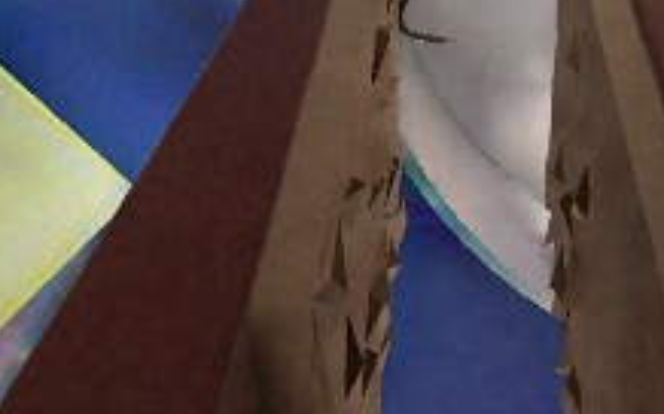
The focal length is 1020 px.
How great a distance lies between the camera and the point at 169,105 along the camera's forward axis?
0.390 ft

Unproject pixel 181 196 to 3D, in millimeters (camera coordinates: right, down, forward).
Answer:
(-5, 0, 38)

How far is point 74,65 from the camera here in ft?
0.386

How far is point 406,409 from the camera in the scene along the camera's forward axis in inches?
5.59

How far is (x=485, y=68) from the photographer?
0.108m

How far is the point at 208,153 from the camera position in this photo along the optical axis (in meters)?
0.040

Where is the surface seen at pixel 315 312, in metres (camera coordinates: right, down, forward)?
(-0.001, 0.003, 0.034)

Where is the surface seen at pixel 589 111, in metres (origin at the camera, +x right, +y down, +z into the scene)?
(0.012, -0.005, 0.048)

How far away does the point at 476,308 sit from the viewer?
0.130 m

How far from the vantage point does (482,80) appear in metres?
0.109

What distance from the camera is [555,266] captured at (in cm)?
6.4

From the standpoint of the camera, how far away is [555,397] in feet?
0.451
